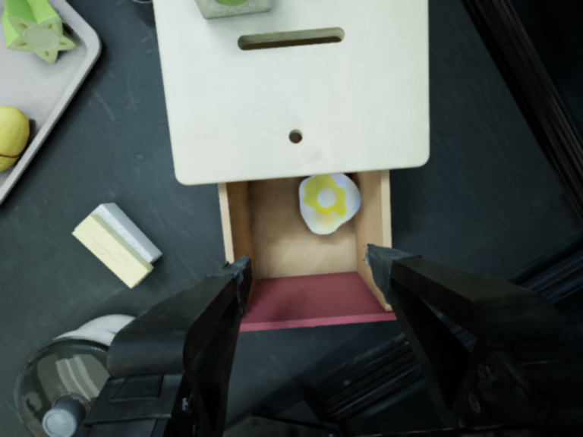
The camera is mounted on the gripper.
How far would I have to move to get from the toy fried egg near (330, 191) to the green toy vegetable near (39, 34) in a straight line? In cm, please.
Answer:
Approx. 27.7cm.
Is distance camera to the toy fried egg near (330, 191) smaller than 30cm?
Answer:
Yes.
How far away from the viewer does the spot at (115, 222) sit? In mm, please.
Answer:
Approx. 255mm.
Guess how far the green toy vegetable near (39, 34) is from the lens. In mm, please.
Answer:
Approx. 225mm.
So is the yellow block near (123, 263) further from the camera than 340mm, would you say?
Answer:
No.
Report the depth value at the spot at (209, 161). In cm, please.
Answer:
Approx. 15.7cm.
